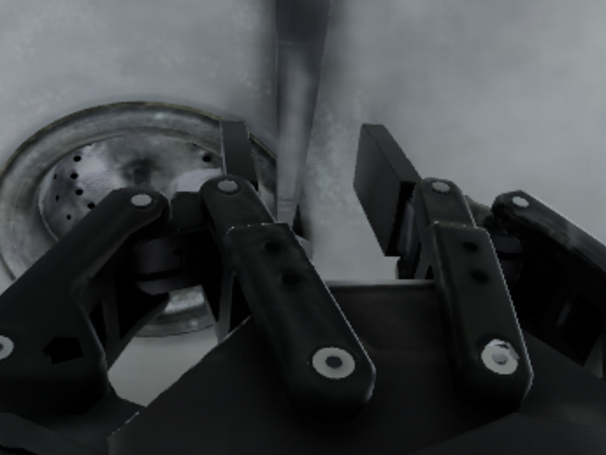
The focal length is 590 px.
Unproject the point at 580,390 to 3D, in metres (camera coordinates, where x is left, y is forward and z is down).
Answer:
(-0.046, 0.088, 0.026)

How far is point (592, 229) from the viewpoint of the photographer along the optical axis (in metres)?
0.235

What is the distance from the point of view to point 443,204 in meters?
0.125

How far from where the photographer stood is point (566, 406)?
8.3cm

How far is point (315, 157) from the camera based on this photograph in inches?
7.65

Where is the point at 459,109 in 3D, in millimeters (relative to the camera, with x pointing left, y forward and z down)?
(-52, 189, -38)

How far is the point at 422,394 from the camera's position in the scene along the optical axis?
0.082m

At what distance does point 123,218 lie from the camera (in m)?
0.109

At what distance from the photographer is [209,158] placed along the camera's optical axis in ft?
0.754

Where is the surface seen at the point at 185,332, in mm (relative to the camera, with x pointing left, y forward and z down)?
(49, 245, 45)

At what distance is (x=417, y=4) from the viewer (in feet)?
0.533

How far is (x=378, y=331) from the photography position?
9.4 cm
